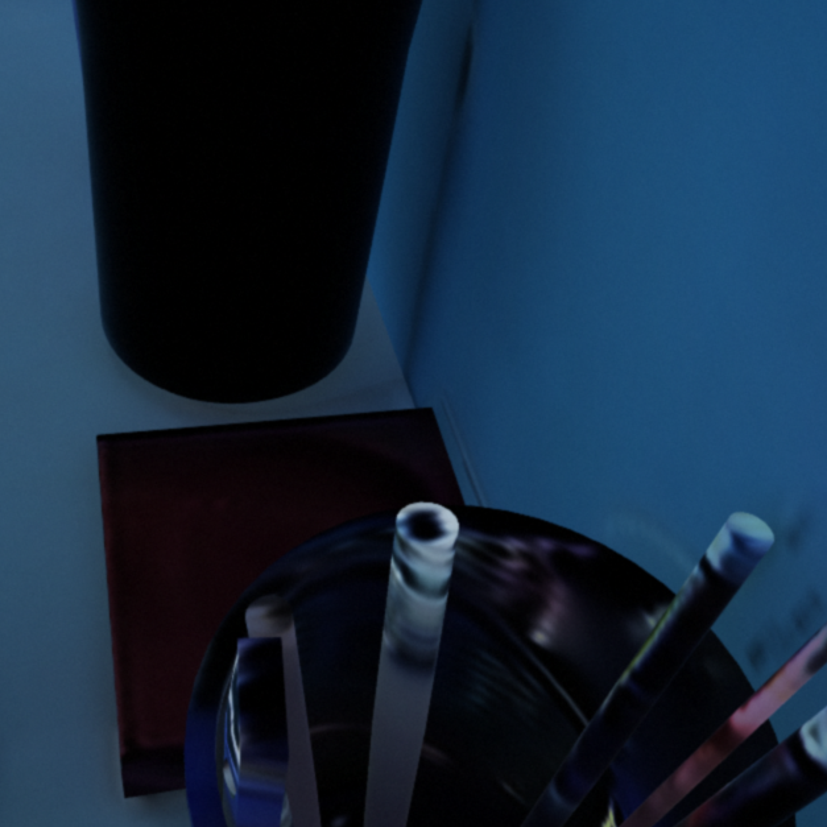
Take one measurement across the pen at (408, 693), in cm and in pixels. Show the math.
Physical size ≈ 1.0 cm
Edges: (376, 689), (431, 696)
Size in the image = sqrt((431 - 376)^2 + (696 - 689)^2) = 55 px
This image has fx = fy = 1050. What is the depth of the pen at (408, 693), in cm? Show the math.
Depth = focal length * physical size / size in the image = 1050 * 1.0 / 55 = 19.1 cm
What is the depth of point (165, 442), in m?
0.302
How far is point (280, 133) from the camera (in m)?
0.265
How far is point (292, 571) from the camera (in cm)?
17.4
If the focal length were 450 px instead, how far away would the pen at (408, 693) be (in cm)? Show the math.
Depth = focal length * physical size / size in the image = 450 * 1.0 / 55 = 8.2 cm
